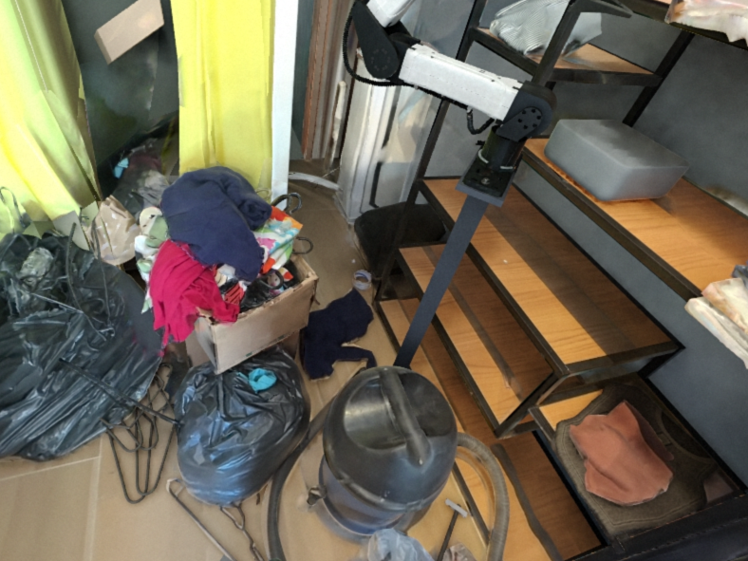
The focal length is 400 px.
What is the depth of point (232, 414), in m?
1.035
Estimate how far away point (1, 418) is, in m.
1.019
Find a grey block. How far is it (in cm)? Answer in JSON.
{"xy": [617, 164], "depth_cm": 68.7}
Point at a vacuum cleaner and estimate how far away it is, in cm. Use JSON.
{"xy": [381, 444], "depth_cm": 82.0}
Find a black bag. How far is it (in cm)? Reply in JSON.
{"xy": [28, 362], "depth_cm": 98.8}
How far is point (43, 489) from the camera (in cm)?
106.3
